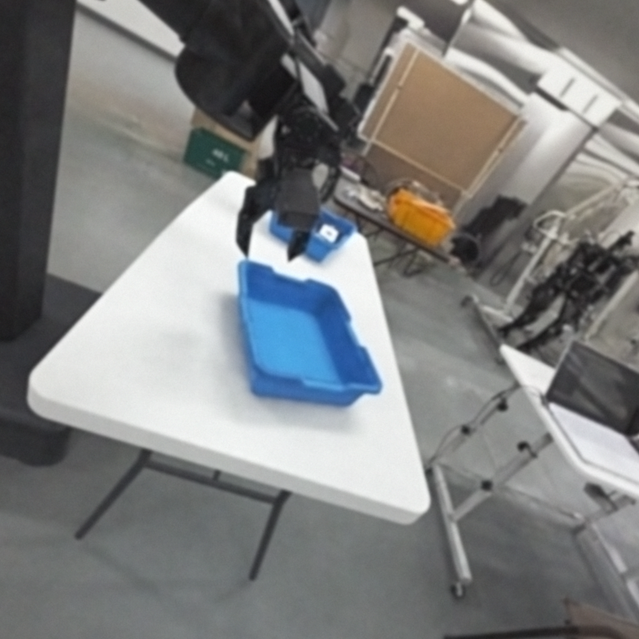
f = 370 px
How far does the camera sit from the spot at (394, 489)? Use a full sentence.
The distance between the lens and the spot at (394, 489) is 22.7 in.

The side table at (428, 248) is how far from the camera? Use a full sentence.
The side table at (428, 248) has a depth from the camera of 81.0 in.

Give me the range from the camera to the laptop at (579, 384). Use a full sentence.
The z-distance from the camera to the laptop at (579, 384) is 49.2 in.

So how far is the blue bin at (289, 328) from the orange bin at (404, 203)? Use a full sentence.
The direct distance between the blue bin at (289, 328) and the orange bin at (404, 203) works out to 57.6 in.

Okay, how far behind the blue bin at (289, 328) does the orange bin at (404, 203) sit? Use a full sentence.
The front-to-back separation from the blue bin at (289, 328) back to the orange bin at (404, 203) is 47.6 in.

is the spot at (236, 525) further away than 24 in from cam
yes

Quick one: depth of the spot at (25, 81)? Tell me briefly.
The camera depth at the spot at (25, 81) is 26.9 in.

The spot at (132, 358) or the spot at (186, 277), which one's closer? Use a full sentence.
Weighing the spot at (186, 277) against the spot at (132, 358) for camera distance, the nearer is the spot at (132, 358).

